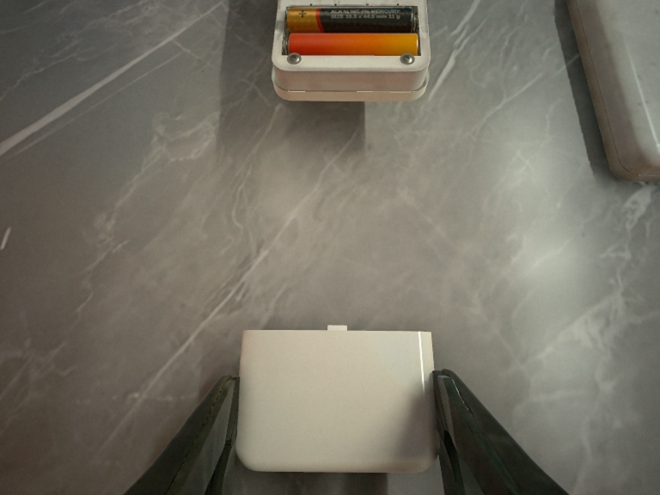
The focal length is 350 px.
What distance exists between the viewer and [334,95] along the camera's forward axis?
12.3 cm

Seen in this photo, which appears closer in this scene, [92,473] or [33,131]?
[92,473]

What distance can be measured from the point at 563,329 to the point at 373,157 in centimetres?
9.7

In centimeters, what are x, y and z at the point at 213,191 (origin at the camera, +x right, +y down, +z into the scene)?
(-4.8, -2.3, 14.4)

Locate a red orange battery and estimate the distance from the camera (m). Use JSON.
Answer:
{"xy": [335, 42], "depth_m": 0.114}

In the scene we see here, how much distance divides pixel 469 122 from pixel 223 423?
0.483ft

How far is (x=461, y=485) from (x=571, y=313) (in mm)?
81

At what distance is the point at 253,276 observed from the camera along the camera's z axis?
0.13m

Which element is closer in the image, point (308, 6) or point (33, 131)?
point (308, 6)

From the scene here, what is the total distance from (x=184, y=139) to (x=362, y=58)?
0.275 feet

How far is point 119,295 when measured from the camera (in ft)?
0.43

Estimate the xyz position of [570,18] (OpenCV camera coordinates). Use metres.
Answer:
(0.117, -0.112, 0.171)

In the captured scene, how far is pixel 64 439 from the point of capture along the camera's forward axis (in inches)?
4.61

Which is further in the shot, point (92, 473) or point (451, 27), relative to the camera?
point (451, 27)

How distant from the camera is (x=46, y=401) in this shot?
0.396ft

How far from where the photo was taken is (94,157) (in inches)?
5.89

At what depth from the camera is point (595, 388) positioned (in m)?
0.12

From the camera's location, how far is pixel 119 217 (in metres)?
0.14
